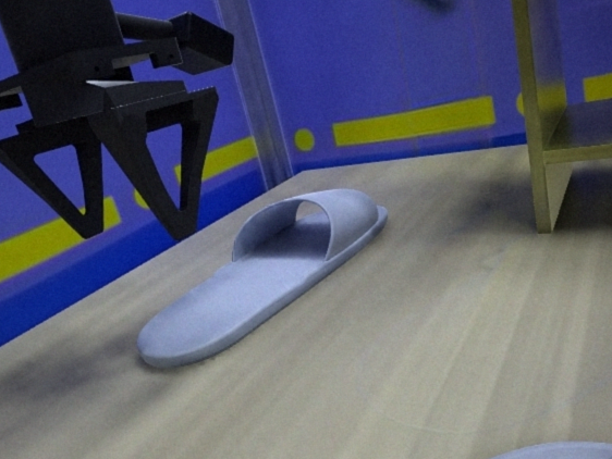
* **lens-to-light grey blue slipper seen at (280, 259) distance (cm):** 41.4
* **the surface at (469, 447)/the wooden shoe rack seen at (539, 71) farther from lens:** wooden shoe rack seen at (539, 71)
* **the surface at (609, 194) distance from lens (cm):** 39.8
